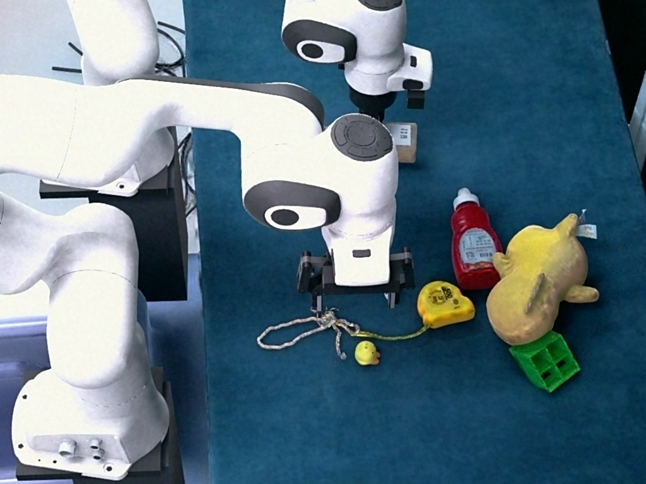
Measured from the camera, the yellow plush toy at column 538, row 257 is 2.3 m away.
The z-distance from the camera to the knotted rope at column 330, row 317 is 2.3 m.
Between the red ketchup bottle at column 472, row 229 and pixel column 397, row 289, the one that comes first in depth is pixel column 397, row 289.
